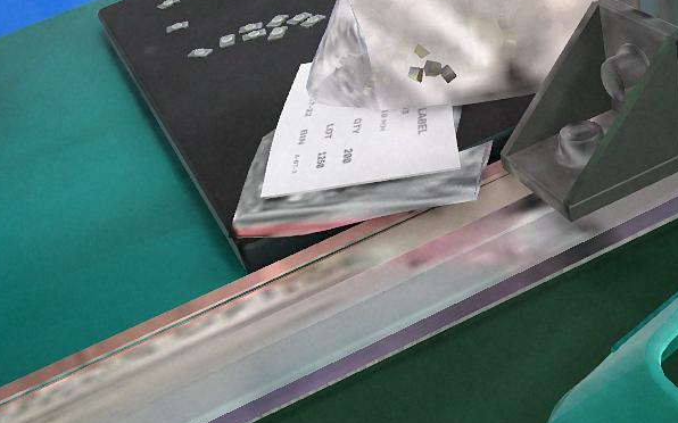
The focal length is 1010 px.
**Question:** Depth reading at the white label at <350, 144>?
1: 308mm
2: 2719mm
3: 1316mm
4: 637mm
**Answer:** 1

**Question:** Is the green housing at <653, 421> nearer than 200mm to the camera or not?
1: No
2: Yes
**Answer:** 2

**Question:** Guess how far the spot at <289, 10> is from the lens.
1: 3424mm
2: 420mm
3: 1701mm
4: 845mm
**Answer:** 2

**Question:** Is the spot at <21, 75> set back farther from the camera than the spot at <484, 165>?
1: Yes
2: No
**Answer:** 1

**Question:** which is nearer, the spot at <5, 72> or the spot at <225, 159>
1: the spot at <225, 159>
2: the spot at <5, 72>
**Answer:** 1

